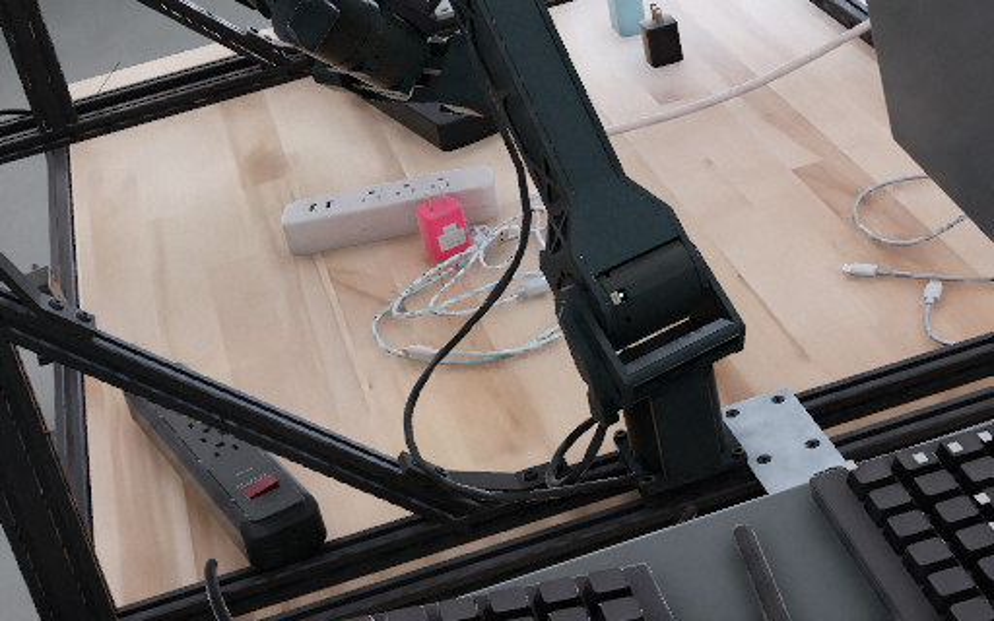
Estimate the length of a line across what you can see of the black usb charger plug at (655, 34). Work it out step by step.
Real size ~ 3.4 cm
Endpoints: (642, 37), (679, 30)
Size in pixels = sqrt((679 - 642)**2 + (37 - 30)**2) = 38 px
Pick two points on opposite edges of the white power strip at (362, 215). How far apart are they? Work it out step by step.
Real size ~ 17.6 cm
Endpoints: (283, 231), (496, 190)
Size in pixels = sqrt((496 - 283)**2 + (231 - 190)**2) = 217 px
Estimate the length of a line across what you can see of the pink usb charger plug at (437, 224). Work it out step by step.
Real size ~ 3.6 cm
Endpoints: (419, 229), (463, 218)
Size in pixels = sqrt((463 - 419)**2 + (229 - 218)**2) = 45 px
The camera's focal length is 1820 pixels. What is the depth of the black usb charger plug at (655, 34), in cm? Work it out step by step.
Distance from the camera = focal length * real size / size in pixels = 1820 * 3.4 / 38 = 162.8 cm
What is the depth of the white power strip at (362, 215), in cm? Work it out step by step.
Distance from the camera = focal length * real size / size in pixels = 1820 * 17.6 / 217 = 147.6 cm
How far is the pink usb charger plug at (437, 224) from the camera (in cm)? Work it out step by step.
Distance from the camera = focal length * real size / size in pixels = 1820 * 3.6 / 45 = 145.6 cm
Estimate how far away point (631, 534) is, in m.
1.051
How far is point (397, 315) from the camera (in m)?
1.338
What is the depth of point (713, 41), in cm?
170.0
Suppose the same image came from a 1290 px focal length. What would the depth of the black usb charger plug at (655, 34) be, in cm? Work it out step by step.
Distance from the camera = focal length * real size / size in pixels = 1290 * 3.4 / 38 = 115.4 cm
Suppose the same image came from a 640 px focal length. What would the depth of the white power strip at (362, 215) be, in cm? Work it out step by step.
Distance from the camera = focal length * real size / size in pixels = 640 * 17.6 / 217 = 51.9 cm
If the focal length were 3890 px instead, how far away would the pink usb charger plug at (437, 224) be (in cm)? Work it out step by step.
Distance from the camera = focal length * real size / size in pixels = 3890 * 3.6 / 45 = 311.2 cm
